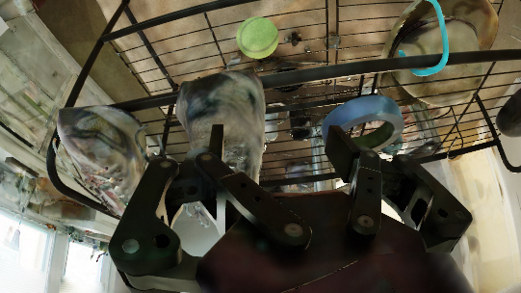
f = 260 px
dist the black metal rack at (204,8) to the green ball at (254,32):
87 millimeters.
the green ball at (254,32) distance from lens:
346 millimeters.
width of the green ball at (254,32) in scene:
61 millimeters.
